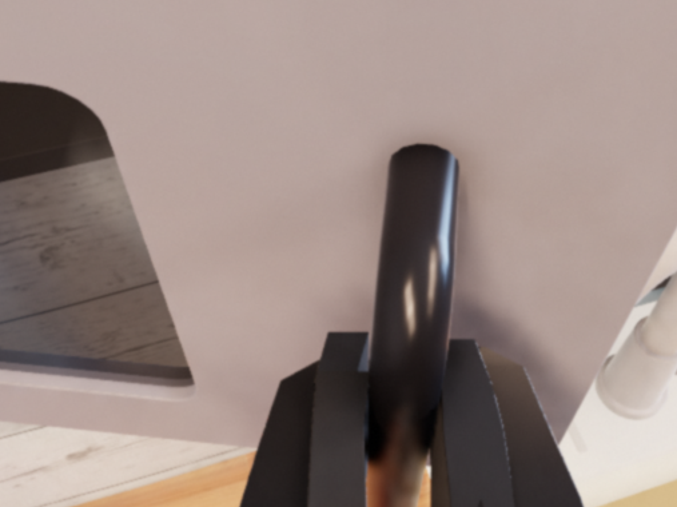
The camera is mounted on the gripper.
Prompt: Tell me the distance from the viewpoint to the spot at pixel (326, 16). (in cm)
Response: 9.6

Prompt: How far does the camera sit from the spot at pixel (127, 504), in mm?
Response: 552

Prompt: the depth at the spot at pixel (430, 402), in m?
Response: 0.109

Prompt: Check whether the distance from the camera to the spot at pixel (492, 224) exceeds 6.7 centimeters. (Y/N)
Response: Y

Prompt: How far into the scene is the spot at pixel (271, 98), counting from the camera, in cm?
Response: 10.8

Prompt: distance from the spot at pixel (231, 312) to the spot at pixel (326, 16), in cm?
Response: 7.4

